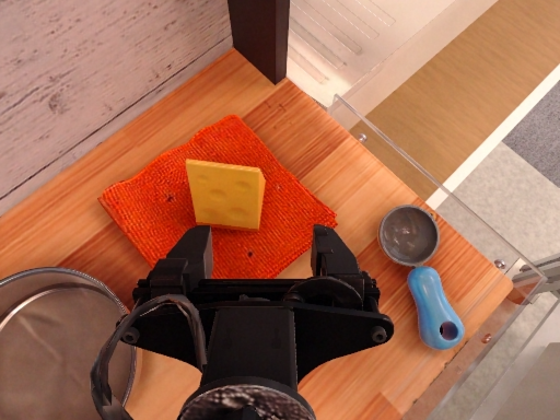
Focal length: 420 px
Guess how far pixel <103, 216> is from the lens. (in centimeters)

26.3

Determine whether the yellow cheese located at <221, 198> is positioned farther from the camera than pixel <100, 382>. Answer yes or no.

yes

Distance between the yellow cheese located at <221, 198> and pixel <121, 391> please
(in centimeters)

12.0

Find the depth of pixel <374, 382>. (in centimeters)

23.5

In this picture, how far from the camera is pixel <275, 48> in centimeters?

26.1

